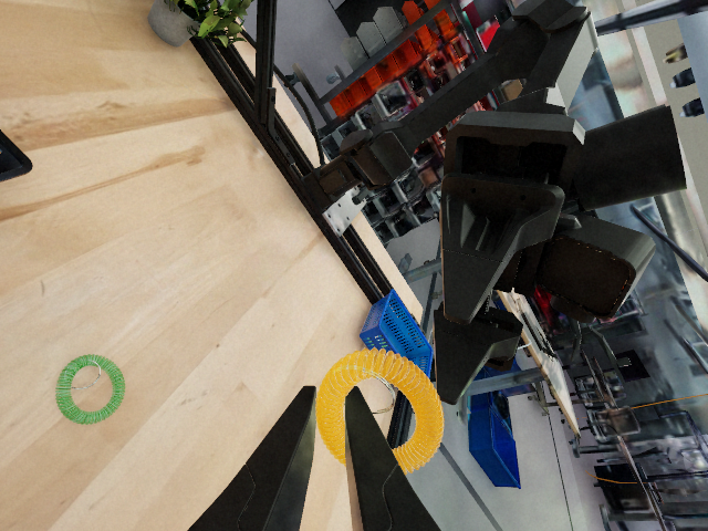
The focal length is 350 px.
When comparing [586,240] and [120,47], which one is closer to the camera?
[586,240]

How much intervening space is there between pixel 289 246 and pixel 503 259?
405 mm

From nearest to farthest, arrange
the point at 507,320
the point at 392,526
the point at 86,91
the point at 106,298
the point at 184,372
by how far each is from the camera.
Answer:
the point at 392,526
the point at 507,320
the point at 106,298
the point at 184,372
the point at 86,91

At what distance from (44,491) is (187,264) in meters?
0.212

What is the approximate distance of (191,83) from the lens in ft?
1.622

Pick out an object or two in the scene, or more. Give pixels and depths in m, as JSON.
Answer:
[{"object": "yellow-orange coiled ring", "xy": [403, 373], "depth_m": 0.102}, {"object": "blue basket", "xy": [372, 322], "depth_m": 0.581}, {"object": "green potted plant", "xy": [185, 17], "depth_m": 0.451}]

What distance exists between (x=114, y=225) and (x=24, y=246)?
0.071 metres

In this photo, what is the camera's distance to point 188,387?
32.9 cm

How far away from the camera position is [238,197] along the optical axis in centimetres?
48.3

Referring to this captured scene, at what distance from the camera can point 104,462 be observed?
25.9cm

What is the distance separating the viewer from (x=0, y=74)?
30.1 centimetres

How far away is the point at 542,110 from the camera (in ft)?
0.920

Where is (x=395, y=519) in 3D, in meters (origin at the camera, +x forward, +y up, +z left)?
(0.068, -0.049, -0.008)

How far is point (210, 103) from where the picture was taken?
511mm

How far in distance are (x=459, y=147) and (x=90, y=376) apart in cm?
31.2

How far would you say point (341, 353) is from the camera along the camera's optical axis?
0.535 metres

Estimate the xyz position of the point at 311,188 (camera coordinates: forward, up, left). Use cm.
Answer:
(59.3, 13.0, 7.2)

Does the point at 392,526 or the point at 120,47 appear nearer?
the point at 392,526
